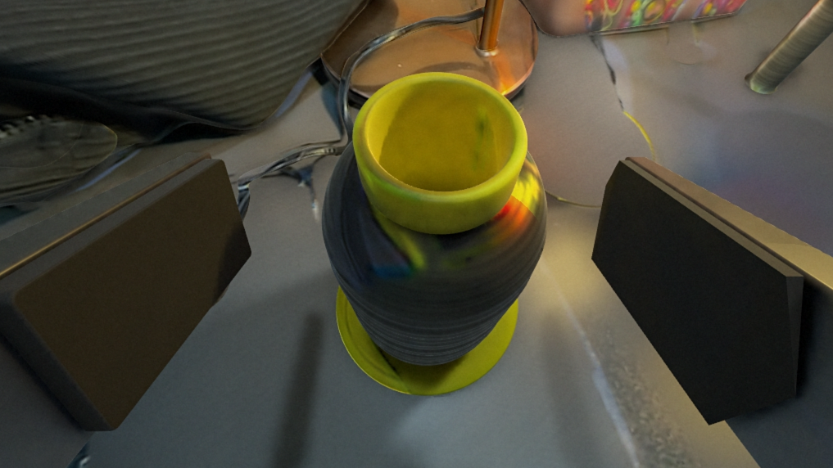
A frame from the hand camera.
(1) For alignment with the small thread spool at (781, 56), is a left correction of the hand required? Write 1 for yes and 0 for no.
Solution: 0
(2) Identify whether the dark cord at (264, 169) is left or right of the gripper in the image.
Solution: Going by the photo, left.
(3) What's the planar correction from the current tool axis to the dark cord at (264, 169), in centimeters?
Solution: Go 7.2cm to the left and 2.1cm down.
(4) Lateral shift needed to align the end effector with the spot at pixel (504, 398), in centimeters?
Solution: 2.7cm to the right, roughly.
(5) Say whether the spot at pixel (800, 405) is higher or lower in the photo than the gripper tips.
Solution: The spot at pixel (800, 405) is lower in the photo.
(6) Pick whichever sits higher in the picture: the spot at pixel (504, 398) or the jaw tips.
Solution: In the picture, the jaw tips appear higher than the spot at pixel (504, 398).
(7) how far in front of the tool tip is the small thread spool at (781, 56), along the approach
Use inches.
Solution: 5.6in forward.
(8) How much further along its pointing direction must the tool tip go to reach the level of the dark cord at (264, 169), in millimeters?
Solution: The dark cord at (264, 169): 84mm.
